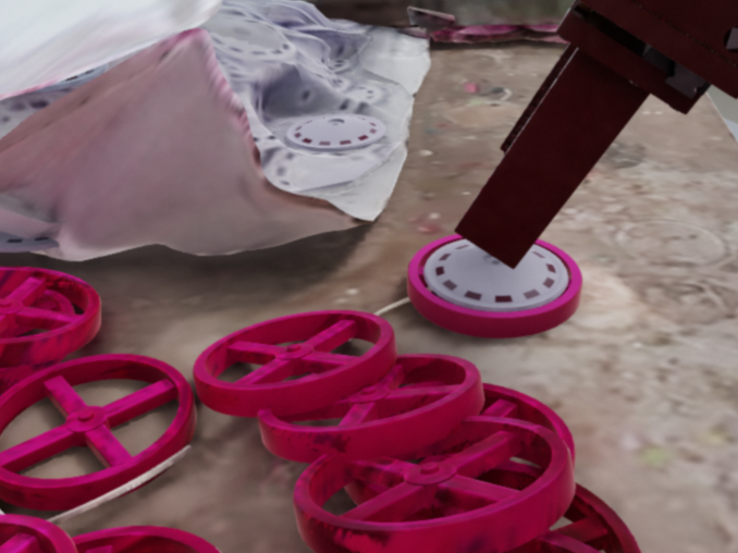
Question: is point x=447, y=545 more distant from the lens than point x=464, y=314
Return a boolean.
Answer: False

Question: Could you estimate how far the magenta wheel located at x=2, y=280 is from the camera? Use m.
Answer: Maybe 0.327 m.

Question: If you stretched a string from point x=447, y=545 straight to the magenta wheel located at x=2, y=280, how long would it be? Use m.
Answer: ~0.225 m

Question: Work out how far point x=355, y=501 is from the camera's viewpoint. Use m.
Answer: Depth: 0.227 m.

